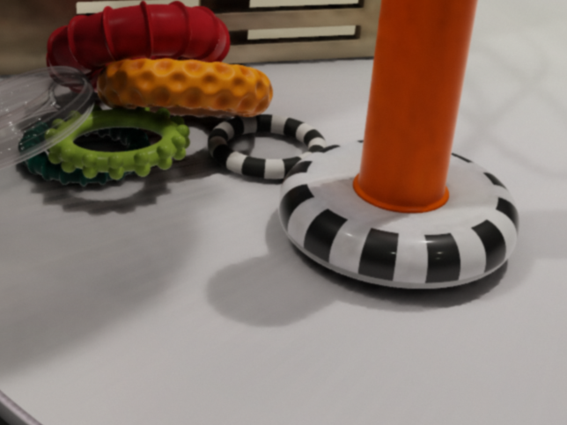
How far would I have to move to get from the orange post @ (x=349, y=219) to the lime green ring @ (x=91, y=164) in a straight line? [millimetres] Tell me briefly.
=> approx 120 millimetres
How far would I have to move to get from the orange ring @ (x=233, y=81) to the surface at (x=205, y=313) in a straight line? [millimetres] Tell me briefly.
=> approx 131 millimetres
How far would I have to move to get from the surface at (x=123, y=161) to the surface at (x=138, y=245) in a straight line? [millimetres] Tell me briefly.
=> approx 41 millimetres
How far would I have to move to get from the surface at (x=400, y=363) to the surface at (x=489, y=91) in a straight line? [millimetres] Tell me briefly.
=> approx 276 millimetres
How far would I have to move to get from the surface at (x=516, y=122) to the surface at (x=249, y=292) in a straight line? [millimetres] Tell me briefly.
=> approx 234 millimetres
